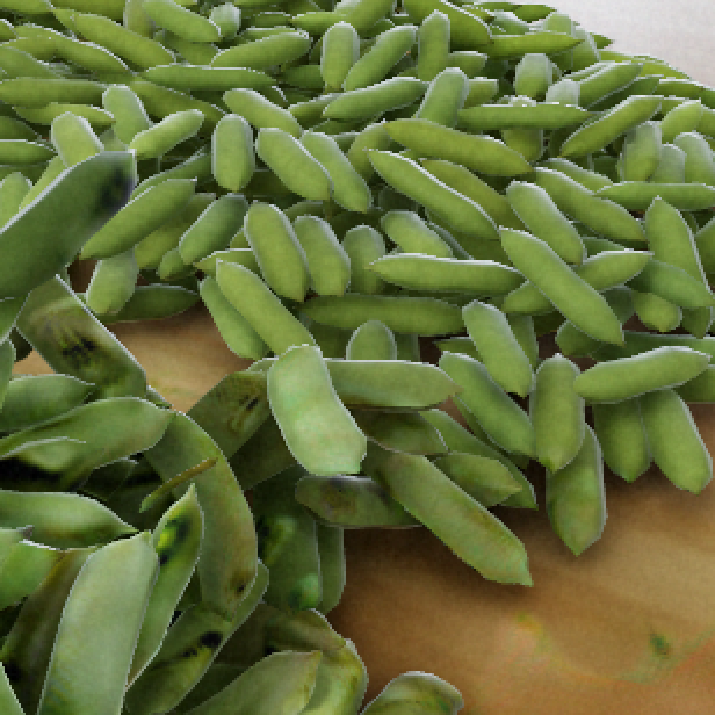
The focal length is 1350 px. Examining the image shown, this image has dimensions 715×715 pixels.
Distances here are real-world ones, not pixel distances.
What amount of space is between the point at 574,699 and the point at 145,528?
9.0 centimetres

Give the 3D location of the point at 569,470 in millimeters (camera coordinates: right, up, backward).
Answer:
(48, -26, -321)

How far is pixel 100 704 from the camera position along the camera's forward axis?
202mm

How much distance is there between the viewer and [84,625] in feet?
0.682

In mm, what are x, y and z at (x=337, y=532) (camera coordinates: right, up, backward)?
(-5, -38, -300)

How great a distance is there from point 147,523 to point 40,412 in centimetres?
3.1

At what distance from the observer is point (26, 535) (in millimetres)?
217

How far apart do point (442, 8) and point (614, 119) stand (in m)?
0.108

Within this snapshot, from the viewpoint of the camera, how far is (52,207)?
0.228m

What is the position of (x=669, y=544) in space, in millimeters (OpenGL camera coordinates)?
(69, -41, -314)

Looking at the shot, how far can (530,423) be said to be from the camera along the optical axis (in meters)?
0.325

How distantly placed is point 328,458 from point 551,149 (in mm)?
232

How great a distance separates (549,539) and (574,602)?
2.0cm

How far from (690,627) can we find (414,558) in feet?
0.191

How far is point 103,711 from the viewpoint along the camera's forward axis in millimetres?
202

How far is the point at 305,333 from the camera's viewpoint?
353mm

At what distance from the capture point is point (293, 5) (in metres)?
0.533

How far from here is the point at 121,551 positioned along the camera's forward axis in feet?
0.715
